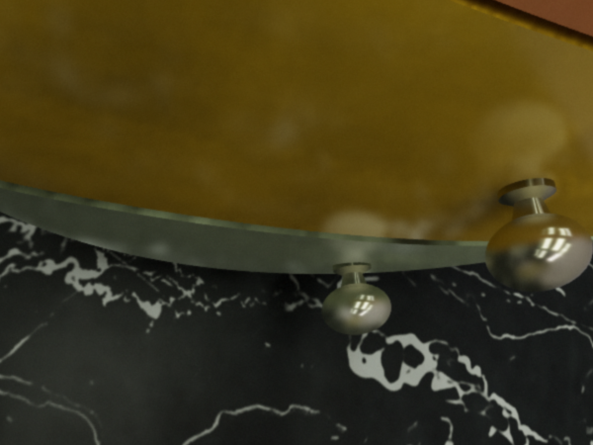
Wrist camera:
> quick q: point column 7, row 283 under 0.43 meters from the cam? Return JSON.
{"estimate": true}
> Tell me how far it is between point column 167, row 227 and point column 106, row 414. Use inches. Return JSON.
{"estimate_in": 3.6}
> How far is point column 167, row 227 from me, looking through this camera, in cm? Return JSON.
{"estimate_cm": 14.7}
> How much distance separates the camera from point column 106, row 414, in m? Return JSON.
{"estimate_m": 0.208}
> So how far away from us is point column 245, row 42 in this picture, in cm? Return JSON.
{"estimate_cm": 8.0}
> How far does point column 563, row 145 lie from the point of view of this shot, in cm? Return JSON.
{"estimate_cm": 10.8}
